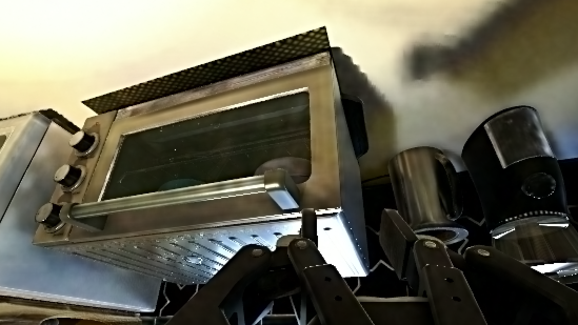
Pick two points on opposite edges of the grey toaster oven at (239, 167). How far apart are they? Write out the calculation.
Real size ≈ 42.4 cm
Edge pixels: (53, 177), (357, 162)
Size in pixels = √((357 - 53)² + (177 - 162)²) = 304 px
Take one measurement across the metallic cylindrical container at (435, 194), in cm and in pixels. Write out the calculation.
Real size ≈ 12.1 cm
Edge pixels: (396, 204), (460, 189)
Size in pixels = √((460 - 396)² + (204 - 189)²) = 66 px
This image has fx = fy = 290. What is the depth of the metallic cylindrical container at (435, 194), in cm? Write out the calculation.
Depth = focal length × real size / size in pixels = 290 × 12.1 / 66 = 53.2 cm
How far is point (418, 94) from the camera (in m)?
0.474
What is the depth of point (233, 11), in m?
0.359
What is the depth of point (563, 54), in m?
0.406
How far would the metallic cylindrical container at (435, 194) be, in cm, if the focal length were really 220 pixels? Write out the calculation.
Depth = focal length × real size / size in pixels = 220 × 12.1 / 66 = 40.3 cm
